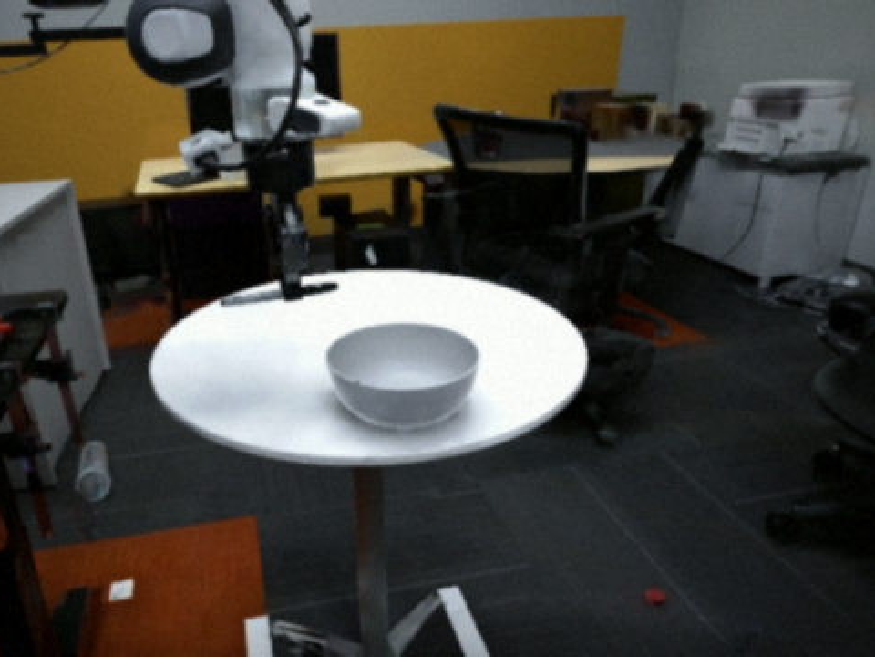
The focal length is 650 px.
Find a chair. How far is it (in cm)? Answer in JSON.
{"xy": [863, 376], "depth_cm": 139.3}
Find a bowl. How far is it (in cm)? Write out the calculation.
Location: (427, 393)
Endpoints: (329, 375), (475, 375)
Apparent size = 475 - 329 = 146 px
Physical size ≈ 15.2 cm
Distance from the camera = focal length * physical size / apparent size = 650 * 15.2 / 146 = 67.7 cm
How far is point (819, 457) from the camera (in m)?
1.737
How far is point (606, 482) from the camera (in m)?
1.758
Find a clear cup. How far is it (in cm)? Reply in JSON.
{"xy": [97, 486], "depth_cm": 183.1}
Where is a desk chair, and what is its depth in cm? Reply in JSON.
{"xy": [498, 168], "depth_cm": 194.2}
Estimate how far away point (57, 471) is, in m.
1.894
